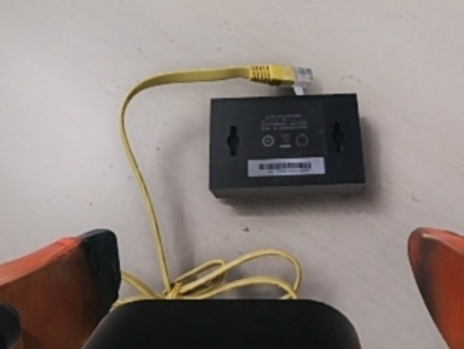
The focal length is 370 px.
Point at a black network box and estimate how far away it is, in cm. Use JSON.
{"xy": [315, 131], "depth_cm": 20.0}
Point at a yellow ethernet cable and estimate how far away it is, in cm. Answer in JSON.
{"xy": [289, 71], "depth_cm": 22.0}
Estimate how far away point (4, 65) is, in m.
0.24
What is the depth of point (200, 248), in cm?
20.6
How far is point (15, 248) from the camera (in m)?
0.21
